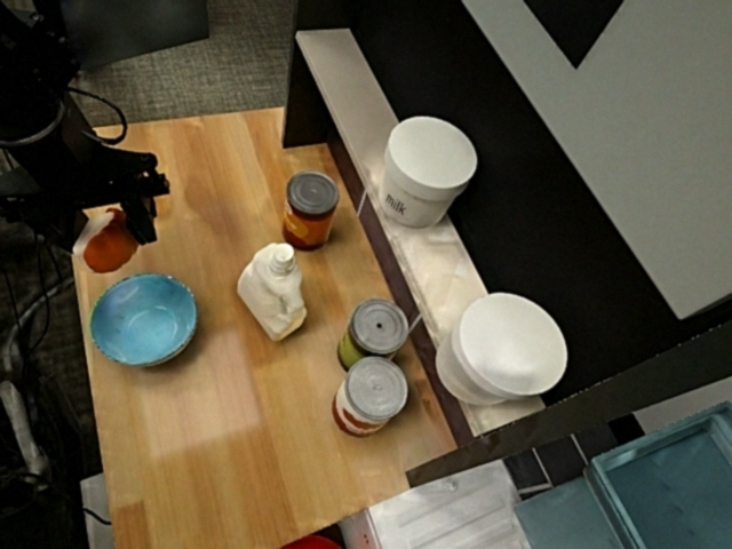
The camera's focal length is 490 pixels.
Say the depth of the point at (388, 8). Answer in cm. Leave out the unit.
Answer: 35.3
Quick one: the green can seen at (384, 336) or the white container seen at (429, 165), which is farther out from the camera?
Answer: green can
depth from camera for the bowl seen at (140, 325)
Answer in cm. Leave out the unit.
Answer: 37.7
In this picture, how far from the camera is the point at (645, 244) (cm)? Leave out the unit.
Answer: 14.1
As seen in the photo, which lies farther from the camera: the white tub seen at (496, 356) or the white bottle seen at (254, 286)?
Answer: white bottle
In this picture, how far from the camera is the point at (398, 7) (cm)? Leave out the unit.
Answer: 34.0
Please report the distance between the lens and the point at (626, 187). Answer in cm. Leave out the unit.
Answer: 14.3
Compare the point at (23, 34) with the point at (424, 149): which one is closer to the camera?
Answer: point at (23, 34)
